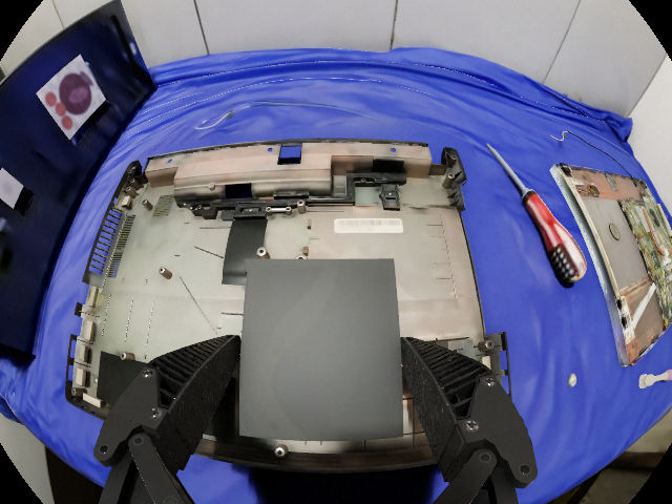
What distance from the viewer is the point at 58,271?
0.181m

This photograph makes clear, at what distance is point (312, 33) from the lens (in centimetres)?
30.5

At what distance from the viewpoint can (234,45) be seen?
314 mm

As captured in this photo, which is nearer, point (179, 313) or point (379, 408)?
point (379, 408)

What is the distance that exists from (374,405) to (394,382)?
16mm

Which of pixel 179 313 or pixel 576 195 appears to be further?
pixel 576 195

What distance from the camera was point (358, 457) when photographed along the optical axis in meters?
0.123

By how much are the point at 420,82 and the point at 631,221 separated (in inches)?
14.31

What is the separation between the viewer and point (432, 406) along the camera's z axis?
8.5 cm

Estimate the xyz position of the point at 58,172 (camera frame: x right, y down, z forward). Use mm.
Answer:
(-315, -90, 173)

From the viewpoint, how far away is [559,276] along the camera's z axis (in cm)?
18.2

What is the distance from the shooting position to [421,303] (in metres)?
0.170

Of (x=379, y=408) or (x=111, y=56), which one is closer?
(x=379, y=408)

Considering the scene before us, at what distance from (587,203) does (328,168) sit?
0.302m

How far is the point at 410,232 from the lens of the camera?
7.63 inches

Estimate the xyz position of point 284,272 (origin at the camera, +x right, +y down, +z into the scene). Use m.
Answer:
(-0.029, 0.012, 0.148)

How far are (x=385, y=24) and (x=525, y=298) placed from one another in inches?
15.60

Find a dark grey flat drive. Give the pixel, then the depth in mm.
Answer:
(305, 315), 138 mm
